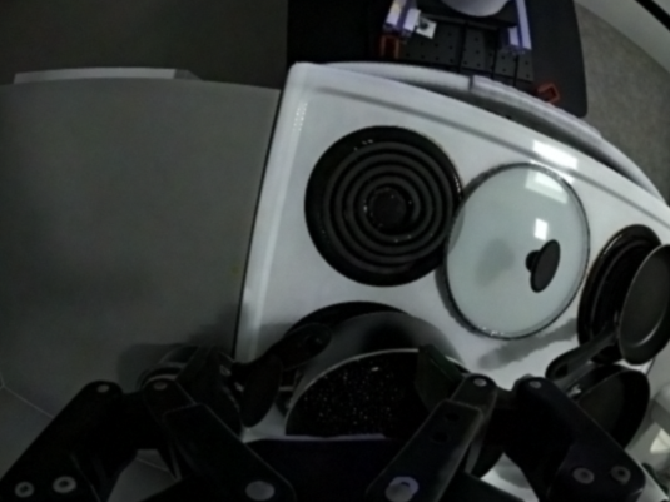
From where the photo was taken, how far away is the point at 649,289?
1.289 ft

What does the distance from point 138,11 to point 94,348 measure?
152.0cm

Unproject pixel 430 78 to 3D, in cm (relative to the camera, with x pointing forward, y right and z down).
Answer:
(41.3, 13.3, -23.6)

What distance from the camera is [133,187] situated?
1.228 feet

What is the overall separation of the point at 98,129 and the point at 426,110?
420 millimetres

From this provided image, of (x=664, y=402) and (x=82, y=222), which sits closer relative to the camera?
(x=82, y=222)

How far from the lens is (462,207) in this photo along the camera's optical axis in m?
0.374

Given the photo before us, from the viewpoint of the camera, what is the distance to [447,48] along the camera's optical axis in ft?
1.586

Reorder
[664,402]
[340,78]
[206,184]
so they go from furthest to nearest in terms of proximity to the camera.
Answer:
[664,402] → [206,184] → [340,78]

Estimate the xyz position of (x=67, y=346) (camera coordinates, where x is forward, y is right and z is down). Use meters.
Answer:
(0.424, -0.445, 0.157)

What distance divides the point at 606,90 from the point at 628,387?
149.7 centimetres

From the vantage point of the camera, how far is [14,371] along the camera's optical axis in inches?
17.43

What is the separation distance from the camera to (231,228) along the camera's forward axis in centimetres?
38.6

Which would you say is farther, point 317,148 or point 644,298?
point 644,298

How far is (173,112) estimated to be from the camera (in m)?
0.356

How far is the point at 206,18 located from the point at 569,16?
131.0cm

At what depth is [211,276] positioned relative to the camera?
1.307ft

